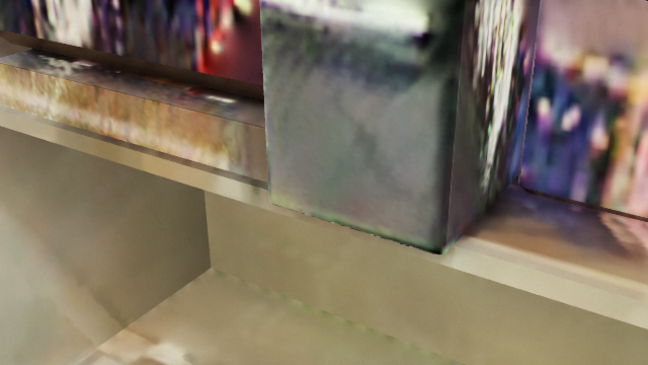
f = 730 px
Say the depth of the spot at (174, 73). 58 centimetres
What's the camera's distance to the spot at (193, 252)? 119 centimetres
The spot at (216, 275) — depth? 121 centimetres
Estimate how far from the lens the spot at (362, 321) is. 109 centimetres
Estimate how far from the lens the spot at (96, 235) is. 100 centimetres
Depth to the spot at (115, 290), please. 105 centimetres
